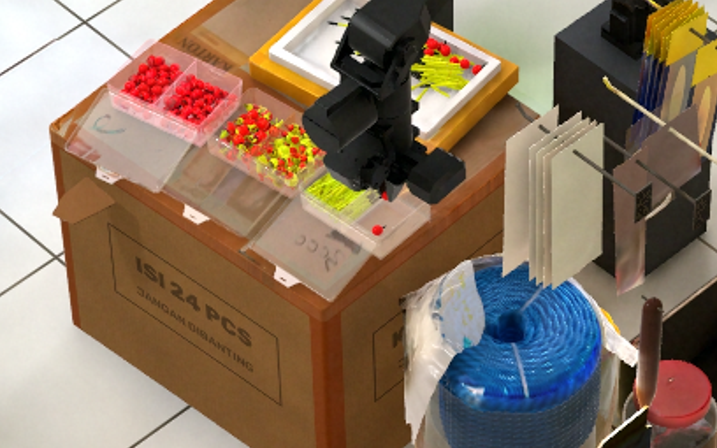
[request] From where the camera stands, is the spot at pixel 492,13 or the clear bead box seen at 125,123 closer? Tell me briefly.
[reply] It looks like the clear bead box seen at 125,123 is nearer.
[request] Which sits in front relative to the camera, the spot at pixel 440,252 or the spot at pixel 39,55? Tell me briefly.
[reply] That's the spot at pixel 440,252.
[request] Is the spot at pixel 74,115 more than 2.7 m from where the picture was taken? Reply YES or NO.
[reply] YES
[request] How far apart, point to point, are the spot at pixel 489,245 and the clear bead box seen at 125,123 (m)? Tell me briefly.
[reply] Somewhere around 0.45 m.
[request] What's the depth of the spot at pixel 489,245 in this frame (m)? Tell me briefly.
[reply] The spot at pixel 489,245 sits about 4.27 m away.
